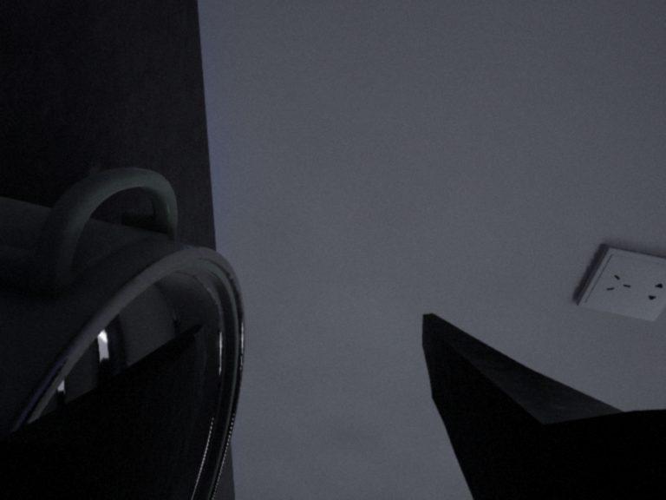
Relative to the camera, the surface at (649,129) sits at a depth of 44.7 cm.
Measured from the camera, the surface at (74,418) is 8.4 cm away.
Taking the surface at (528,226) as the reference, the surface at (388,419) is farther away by 25.0 cm.
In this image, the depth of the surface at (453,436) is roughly 11.5 cm.
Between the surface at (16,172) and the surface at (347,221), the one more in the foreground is the surface at (16,172).
